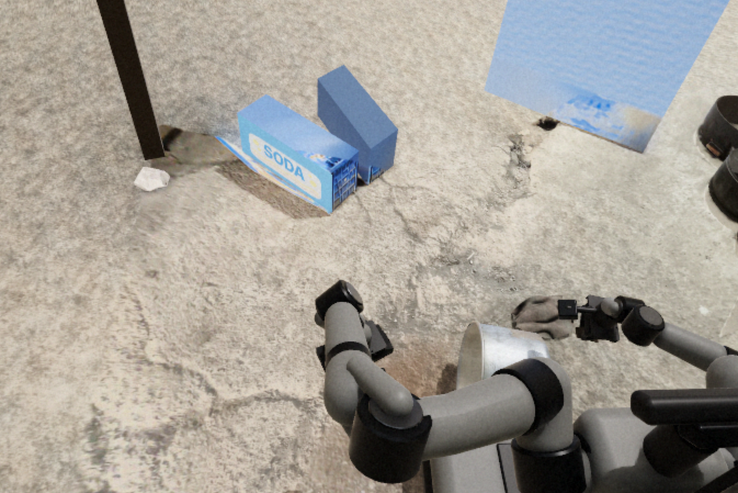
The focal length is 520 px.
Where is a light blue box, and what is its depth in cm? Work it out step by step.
Location: (285, 129)
Edges: (241, 110), (355, 188)
Span in pixels = √((355 - 241)² + (188 - 110)²) = 138 px
True span ≈ 50.0 cm
Distance = focal length × true span / span in pixels = 520 × 50.0 / 138 = 188.4 cm
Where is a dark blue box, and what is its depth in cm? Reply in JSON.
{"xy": [375, 141], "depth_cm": 183.2}
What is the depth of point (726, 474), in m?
0.55
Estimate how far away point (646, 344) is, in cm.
102.1
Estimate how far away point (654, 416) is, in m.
0.61
